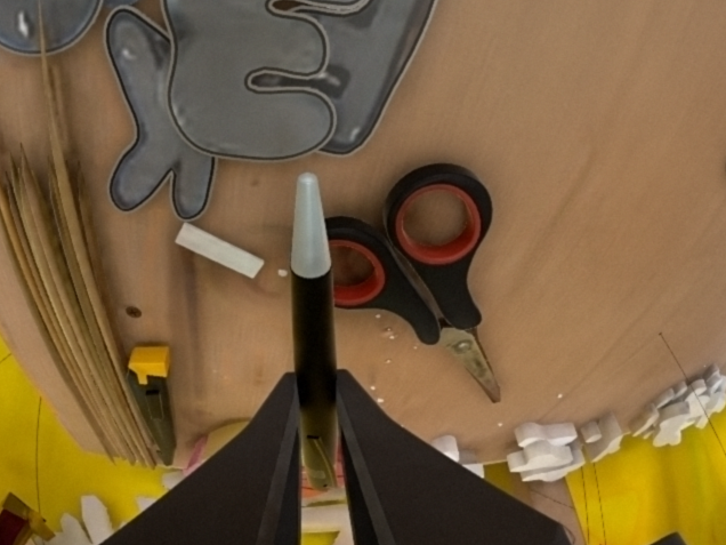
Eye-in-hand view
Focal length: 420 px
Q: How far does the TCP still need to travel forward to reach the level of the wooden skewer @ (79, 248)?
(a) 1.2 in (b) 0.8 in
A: a
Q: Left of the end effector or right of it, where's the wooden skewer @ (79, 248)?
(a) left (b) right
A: a
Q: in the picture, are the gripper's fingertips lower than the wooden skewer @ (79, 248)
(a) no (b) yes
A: b
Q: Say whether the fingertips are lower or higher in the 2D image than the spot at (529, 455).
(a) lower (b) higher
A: b
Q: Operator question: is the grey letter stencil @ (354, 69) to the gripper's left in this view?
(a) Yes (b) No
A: b
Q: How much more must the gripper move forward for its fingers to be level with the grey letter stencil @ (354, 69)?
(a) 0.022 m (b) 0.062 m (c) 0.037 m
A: a
